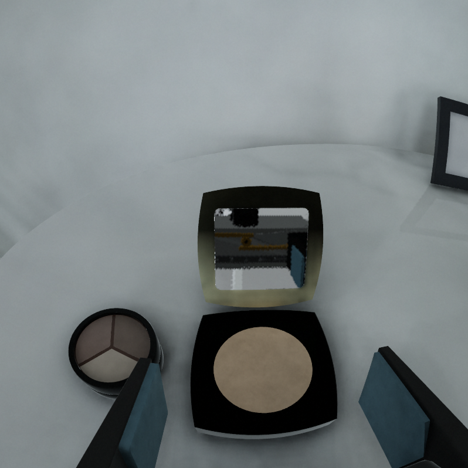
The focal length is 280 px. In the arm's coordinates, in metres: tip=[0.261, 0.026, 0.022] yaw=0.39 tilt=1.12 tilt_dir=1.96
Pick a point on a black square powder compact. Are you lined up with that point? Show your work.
Black square powder compact: at (276, 385)
Going straight down, the gripper lands at: (262, 408)
Offset right in the picture ≈ 0.007 m
Offset up in the picture ≈ 0.011 m
Picture right, in the arm's axes = (cos(yaw), sin(yaw)) = (cos(0.39), sin(0.39)) = (0.925, 0.380)
Picture up, in the arm's axes = (-sin(yaw), cos(yaw)) = (-0.380, 0.925)
Move = offset right · picture right + offset up · picture up = 0.007 · (0.925, 0.380) + 0.011 · (-0.380, 0.925) = (0.002, 0.013) m
Goal = tip + move = (0.261, 0.026) + (0.002, 0.013) = (0.263, 0.039) m
Length of the move = √(0.002² + 0.013²) = 0.013 m
Lined up (within 0.02 m)? 0.013 < 0.02, so yes
